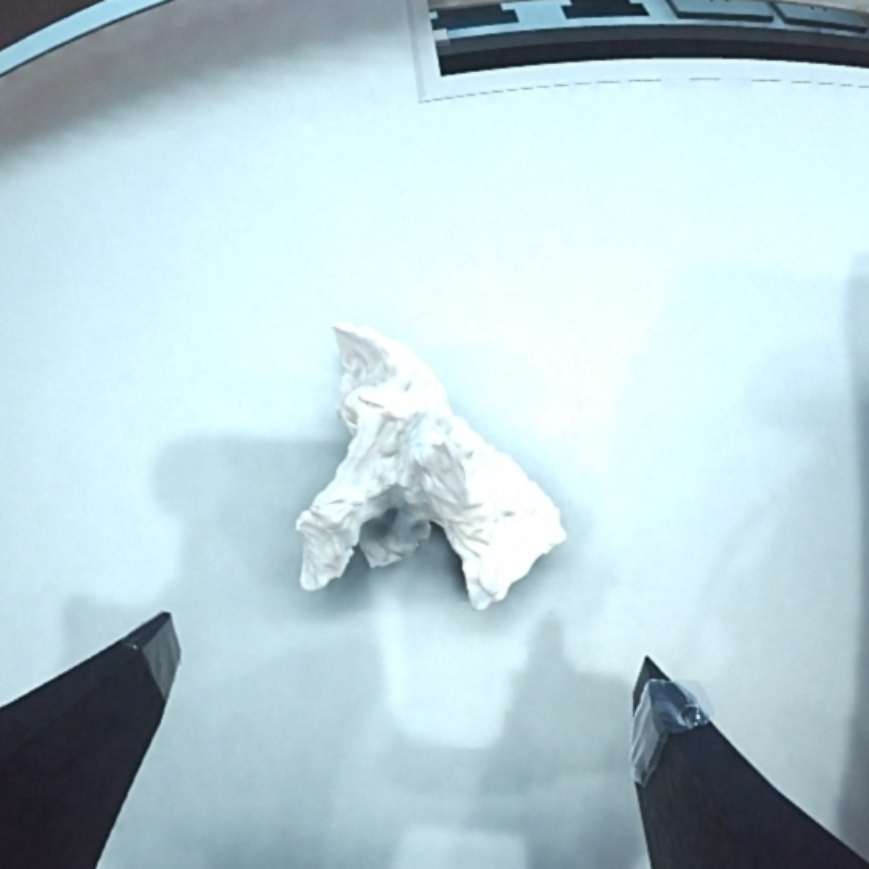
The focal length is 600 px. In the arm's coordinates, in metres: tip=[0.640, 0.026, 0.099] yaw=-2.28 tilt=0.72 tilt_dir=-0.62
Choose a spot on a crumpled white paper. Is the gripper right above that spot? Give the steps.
Crumpled white paper: pixel (506, 517)
Spot straight below the gripper: (432, 659)
Offset right in the picture ~ 0.018 m
Offset up in the picture ~ 0.035 m
Picture right, in the arm's axes = (cos(yaw), sin(yaw)) = (cos(-2.28), sin(-2.28)) = (-0.651, -0.759)
Picture up, in the arm's axes = (-sin(yaw), cos(yaw)) = (0.759, -0.651)
Move = offset right * picture right + offset up * picture up = 0.018 * (-0.651, -0.759) + 0.035 * (0.759, -0.651) = (0.015, -0.036) m
New position = tip + move = (0.640, 0.026) + (0.015, -0.036) = (0.655, -0.010) m
Length of the move = sqrt(0.015**2 + (-0.036)**2) = 0.039 m
Lined up (within 0.02 m)? 0.039 >= 0.02, so no
